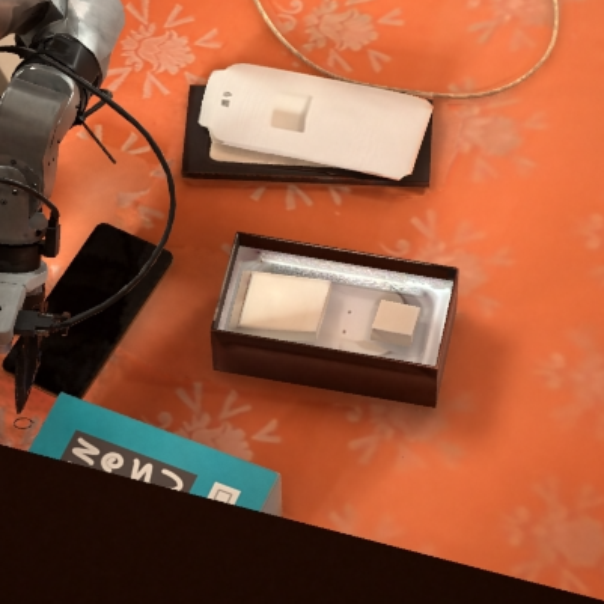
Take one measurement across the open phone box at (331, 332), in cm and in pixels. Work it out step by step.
Real size ≈ 11.3 cm
Opposite edges: (322, 388), (345, 248)
Size in pixels = √((345 − 322)² + (388 − 248)²) = 142 px
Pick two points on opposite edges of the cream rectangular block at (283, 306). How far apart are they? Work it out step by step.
Real size ≈ 7.3 cm
Opposite edges: (235, 298), (325, 313)
Size in pixels = √((325 − 235)² + (313 − 298)²) = 91 px
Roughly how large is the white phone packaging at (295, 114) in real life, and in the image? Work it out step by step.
Real size ≈ 18.8 cm
Opposite edges: (203, 96), (421, 140)
Size in pixels = √((421 − 203)² + (140 − 96)²) = 222 px
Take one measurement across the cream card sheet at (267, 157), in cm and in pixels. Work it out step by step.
Real size ≈ 10.4 cm
Opposite edges: (211, 151), (334, 166)
Size in pixels = √((334 − 211)² + (166 − 151)²) = 124 px
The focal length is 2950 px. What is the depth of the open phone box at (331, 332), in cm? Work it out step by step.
Distance from the camera = focal length × real size ÷ size in pixels = 2950 × 11.3 ÷ 142 = 234.8 cm
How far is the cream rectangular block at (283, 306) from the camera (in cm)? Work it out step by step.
Distance from the camera = focal length × real size ÷ size in pixels = 2950 × 7.3 ÷ 91 = 236.6 cm
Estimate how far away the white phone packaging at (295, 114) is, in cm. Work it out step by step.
Distance from the camera = focal length × real size ÷ size in pixels = 2950 × 18.8 ÷ 222 = 249.8 cm
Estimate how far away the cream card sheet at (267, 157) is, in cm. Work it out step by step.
Distance from the camera = focal length × real size ÷ size in pixels = 2950 × 10.4 ÷ 124 = 247.4 cm
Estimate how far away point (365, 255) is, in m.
2.343
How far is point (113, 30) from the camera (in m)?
2.325
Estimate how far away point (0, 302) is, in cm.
221.2
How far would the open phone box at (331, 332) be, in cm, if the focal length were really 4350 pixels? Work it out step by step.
Distance from the camera = focal length × real size ÷ size in pixels = 4350 × 11.3 ÷ 142 = 346.2 cm
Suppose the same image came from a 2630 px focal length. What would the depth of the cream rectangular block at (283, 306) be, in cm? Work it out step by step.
Distance from the camera = focal length × real size ÷ size in pixels = 2630 × 7.3 ÷ 91 = 211.0 cm
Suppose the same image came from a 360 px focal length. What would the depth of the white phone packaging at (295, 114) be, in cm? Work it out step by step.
Distance from the camera = focal length × real size ÷ size in pixels = 360 × 18.8 ÷ 222 = 30.5 cm
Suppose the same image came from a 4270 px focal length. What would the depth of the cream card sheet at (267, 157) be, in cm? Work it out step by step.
Distance from the camera = focal length × real size ÷ size in pixels = 4270 × 10.4 ÷ 124 = 358.1 cm
